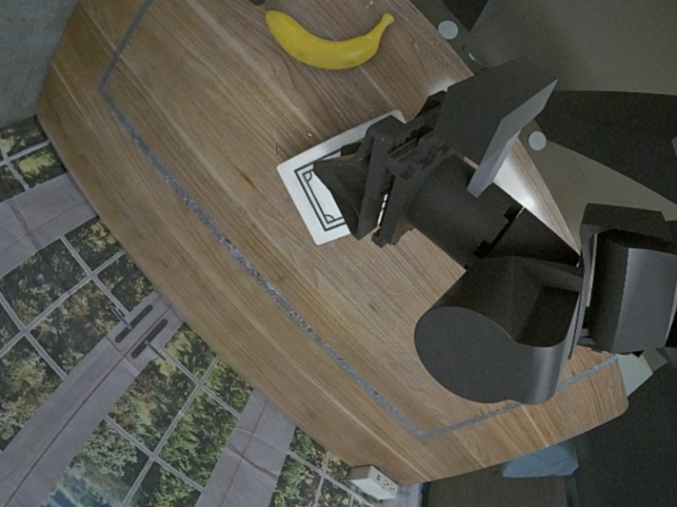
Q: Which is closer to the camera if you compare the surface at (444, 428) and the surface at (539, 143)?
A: The surface at (444, 428)
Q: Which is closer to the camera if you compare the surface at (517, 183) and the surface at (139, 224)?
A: The surface at (517, 183)
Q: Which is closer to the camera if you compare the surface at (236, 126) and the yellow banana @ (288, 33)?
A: The yellow banana @ (288, 33)
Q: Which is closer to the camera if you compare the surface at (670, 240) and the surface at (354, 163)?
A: The surface at (670, 240)
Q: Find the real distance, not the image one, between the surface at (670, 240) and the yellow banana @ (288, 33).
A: 0.441 metres
